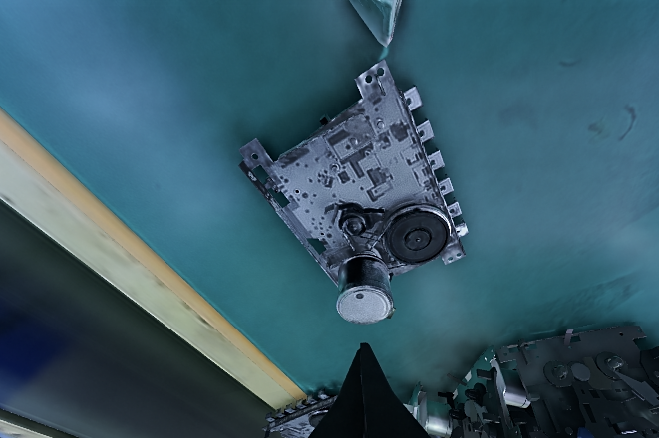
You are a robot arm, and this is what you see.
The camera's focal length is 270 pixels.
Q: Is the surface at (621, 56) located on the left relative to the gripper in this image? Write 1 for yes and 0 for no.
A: 0
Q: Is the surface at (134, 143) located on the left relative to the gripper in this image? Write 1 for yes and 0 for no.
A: 1
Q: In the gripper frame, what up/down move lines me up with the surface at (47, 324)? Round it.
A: 3 inches down
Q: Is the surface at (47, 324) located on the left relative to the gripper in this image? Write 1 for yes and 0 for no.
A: 1
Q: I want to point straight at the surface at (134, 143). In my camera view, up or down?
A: up
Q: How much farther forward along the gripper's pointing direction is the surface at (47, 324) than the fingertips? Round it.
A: 5 inches
